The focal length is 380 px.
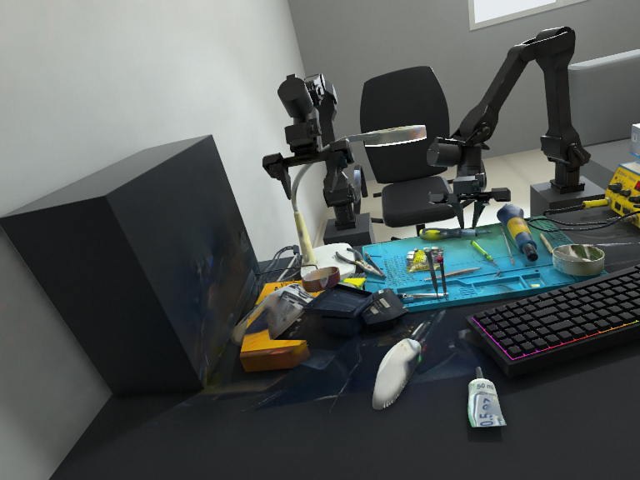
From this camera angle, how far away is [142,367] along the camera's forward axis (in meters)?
0.677

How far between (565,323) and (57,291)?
0.796 m

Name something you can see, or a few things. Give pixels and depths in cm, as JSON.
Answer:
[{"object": "white glue tube", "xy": [480, 405], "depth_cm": 51.0}, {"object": "white computer mouse", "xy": [389, 376], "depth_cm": 58.2}, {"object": "computer tower", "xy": [119, 254], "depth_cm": 56.7}, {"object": "orange box", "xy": [275, 353], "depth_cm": 66.9}, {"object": "black plastic case", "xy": [332, 307], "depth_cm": 73.6}, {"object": "black keyboard", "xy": [517, 349], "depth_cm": 54.0}]

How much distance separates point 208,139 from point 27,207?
37.9 cm

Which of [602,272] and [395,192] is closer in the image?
[602,272]

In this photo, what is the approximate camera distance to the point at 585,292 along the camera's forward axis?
61.5 cm

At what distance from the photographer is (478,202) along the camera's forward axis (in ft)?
2.967

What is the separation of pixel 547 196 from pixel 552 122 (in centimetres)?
19.5

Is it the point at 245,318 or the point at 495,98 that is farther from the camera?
the point at 495,98

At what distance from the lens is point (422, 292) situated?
0.781m

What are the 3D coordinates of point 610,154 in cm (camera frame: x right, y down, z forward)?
(133.3, -39.2, 173.7)

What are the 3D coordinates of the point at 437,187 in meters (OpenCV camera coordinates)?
(0.585, -0.260, 1.891)

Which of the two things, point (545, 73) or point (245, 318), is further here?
point (545, 73)

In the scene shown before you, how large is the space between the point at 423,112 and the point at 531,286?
1432 mm

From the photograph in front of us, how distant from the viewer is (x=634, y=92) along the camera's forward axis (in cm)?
174.4

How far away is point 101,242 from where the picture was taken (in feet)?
1.838

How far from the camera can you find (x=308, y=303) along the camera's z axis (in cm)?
73.9

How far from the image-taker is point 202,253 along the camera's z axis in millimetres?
749
